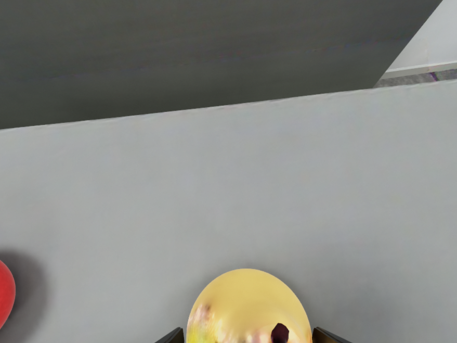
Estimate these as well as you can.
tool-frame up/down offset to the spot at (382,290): 0.017 m down
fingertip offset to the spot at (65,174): 0.169 m to the left, then 0.059 m up, then 0.110 m forward
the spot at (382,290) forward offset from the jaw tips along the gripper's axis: 0.045 m
